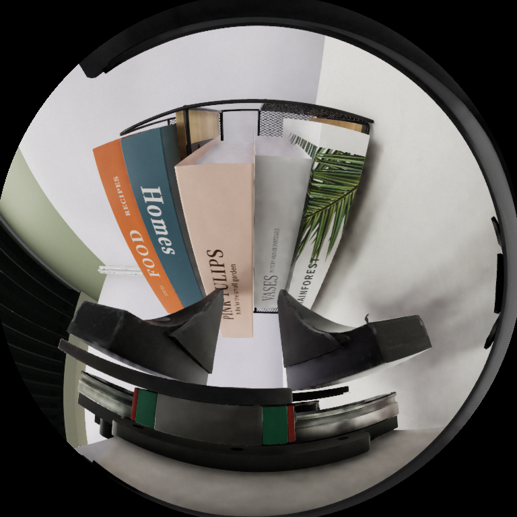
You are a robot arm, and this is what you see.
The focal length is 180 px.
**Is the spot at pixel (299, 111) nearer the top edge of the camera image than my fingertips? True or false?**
true

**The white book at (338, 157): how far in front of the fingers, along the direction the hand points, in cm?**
5

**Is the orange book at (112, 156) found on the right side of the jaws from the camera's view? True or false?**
false

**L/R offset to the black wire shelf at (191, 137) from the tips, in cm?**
6 left

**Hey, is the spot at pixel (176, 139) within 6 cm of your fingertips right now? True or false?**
false

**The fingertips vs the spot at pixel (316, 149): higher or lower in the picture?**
lower

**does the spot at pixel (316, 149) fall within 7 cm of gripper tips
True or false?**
false

